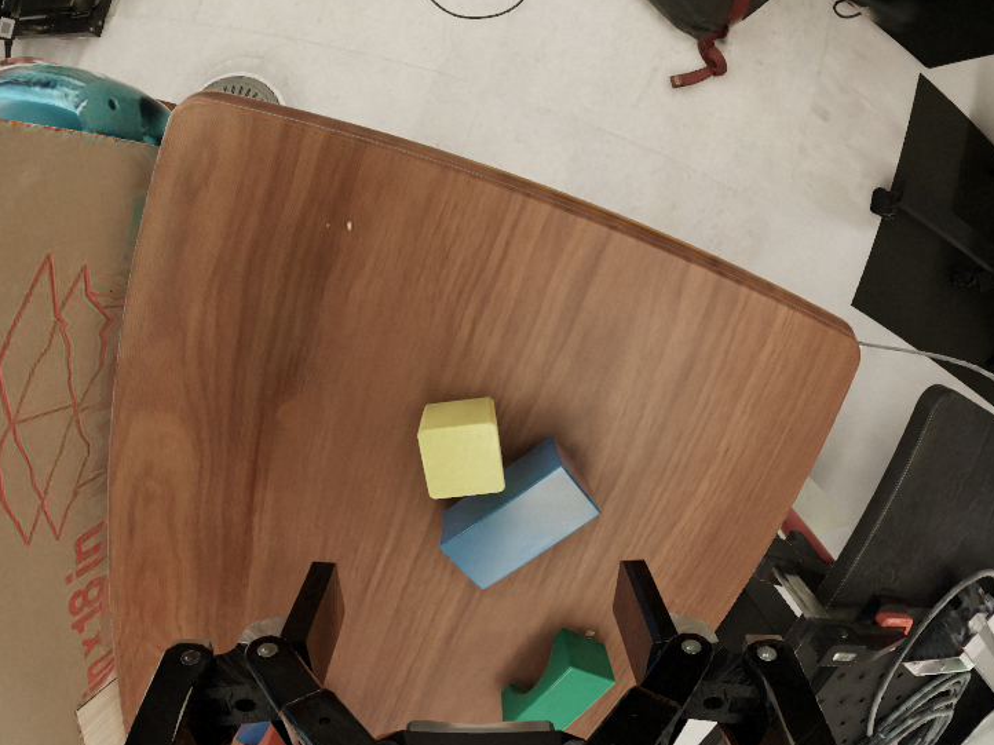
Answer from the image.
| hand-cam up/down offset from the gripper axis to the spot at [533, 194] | Up: 11.7 centimeters. |
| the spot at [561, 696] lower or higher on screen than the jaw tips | Lower. |
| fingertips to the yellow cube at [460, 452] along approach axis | 3.4 centimeters. |
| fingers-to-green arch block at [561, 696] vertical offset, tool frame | Down: 11.0 centimeters. |
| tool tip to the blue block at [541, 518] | 4.3 centimeters. |
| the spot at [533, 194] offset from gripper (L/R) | Right: 2.1 centimeters. |
